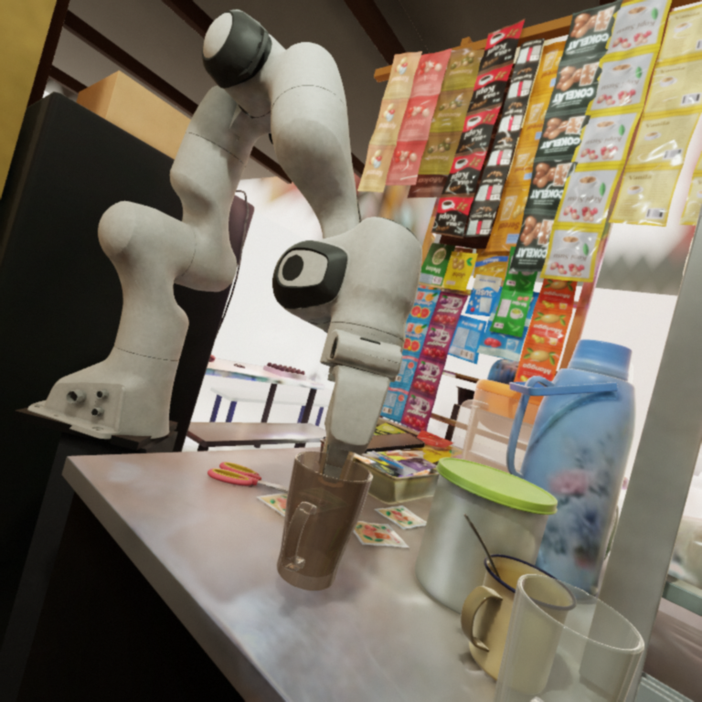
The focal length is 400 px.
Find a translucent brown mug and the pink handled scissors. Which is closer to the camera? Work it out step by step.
Translucent brown mug: at (303, 564), depth ≈ 37.4 cm
Pink handled scissors: at (238, 477), depth ≈ 63.8 cm
Compare the depths: 37.4 < 63.8
Closer to the camera: translucent brown mug
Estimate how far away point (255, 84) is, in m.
0.596
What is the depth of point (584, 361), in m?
0.591
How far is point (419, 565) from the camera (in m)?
0.492
